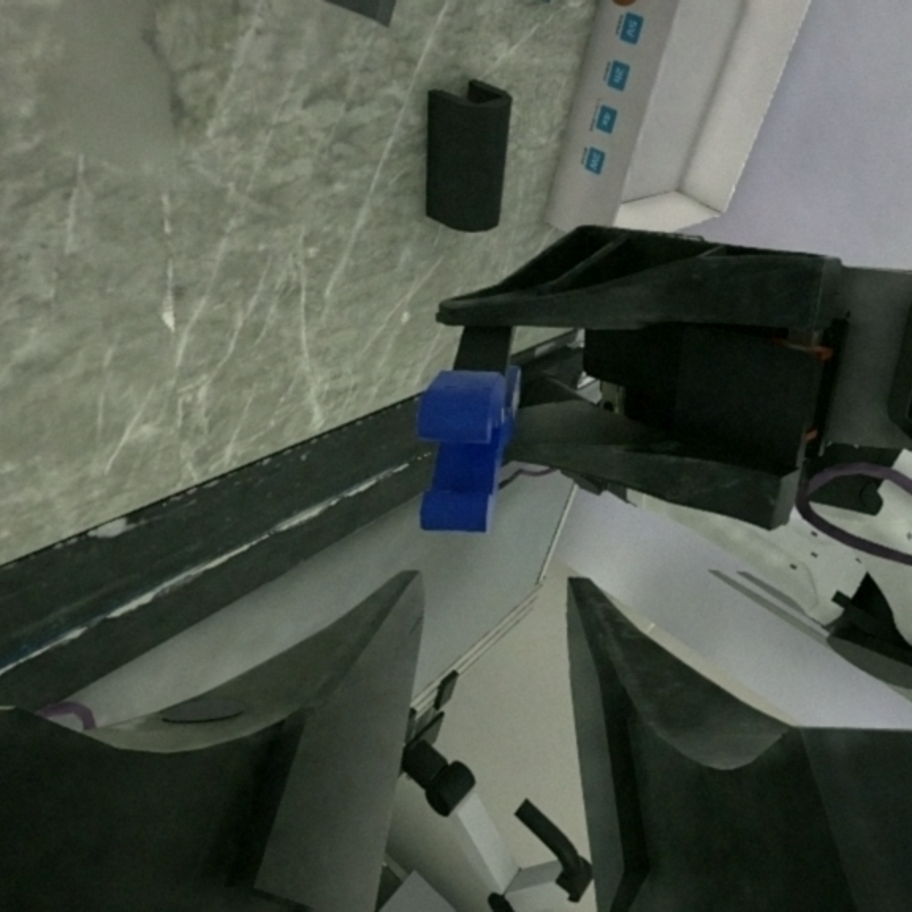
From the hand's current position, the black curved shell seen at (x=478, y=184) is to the left.
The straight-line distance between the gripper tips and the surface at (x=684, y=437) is 135 mm.
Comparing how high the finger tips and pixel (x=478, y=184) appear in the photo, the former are lower.
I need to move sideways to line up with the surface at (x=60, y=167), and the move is 170 mm to the left.
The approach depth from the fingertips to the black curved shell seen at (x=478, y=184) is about 324 mm.
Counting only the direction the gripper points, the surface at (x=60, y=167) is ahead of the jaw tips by 180 mm.
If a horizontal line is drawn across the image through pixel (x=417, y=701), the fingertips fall above it.
